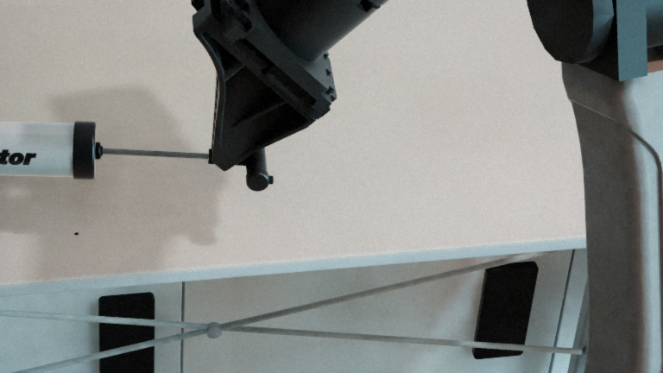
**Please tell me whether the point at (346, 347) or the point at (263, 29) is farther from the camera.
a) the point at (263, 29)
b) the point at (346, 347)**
b

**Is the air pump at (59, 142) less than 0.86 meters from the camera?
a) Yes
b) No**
b

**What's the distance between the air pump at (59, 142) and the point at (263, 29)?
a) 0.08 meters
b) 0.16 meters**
b

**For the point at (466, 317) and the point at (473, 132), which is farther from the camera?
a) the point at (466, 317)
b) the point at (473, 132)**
a

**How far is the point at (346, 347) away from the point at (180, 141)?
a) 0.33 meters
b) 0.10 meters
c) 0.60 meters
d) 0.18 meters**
c

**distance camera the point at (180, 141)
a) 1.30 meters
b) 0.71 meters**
a

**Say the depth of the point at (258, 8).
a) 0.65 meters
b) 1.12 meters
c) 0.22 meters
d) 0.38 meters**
b

